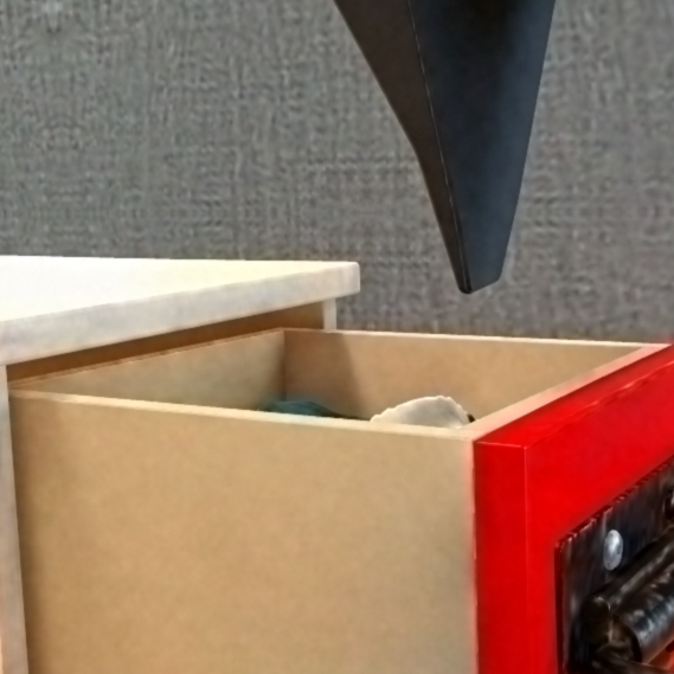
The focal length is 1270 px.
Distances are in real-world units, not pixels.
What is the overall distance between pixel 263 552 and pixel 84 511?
0.143ft

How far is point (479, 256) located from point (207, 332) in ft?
0.520

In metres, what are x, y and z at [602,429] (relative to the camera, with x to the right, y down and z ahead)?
(0.050, 0.017, 0.235)

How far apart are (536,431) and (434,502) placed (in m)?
0.021

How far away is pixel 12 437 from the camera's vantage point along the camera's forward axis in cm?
26.5

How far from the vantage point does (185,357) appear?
1.064 feet

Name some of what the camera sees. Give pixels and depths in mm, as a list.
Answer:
- drawer (357, 585): 225 mm

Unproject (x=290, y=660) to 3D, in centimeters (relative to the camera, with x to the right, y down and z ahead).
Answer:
(-0.9, 6.0, 23.5)

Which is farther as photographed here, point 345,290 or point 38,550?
point 345,290

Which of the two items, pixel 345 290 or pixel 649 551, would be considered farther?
pixel 345 290

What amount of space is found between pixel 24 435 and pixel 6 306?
0.030 m

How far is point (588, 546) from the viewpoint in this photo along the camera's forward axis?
0.227 metres

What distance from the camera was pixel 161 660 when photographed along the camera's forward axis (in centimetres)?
25.2

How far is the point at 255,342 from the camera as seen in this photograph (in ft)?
1.145

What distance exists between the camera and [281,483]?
0.231 metres

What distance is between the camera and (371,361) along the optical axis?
346 mm

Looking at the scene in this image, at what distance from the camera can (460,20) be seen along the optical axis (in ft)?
0.799

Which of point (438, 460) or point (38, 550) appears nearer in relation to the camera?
point (438, 460)
